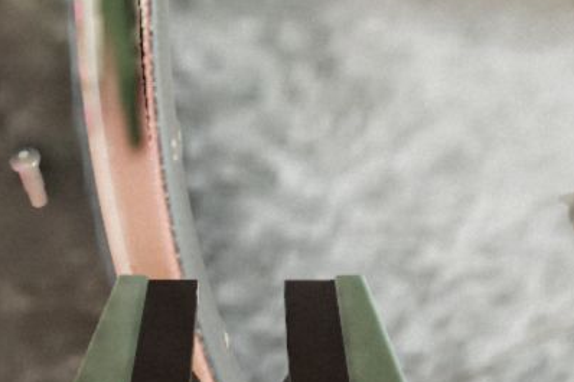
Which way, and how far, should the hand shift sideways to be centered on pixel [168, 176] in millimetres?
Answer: 13 mm left
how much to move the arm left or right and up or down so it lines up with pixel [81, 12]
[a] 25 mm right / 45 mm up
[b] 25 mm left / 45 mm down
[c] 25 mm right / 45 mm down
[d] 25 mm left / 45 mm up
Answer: [d]
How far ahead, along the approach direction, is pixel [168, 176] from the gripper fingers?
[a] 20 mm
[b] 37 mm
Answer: [b]
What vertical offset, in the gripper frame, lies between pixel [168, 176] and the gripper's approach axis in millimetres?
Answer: 12 mm up
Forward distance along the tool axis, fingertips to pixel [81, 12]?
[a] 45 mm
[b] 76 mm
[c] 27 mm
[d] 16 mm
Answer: [c]
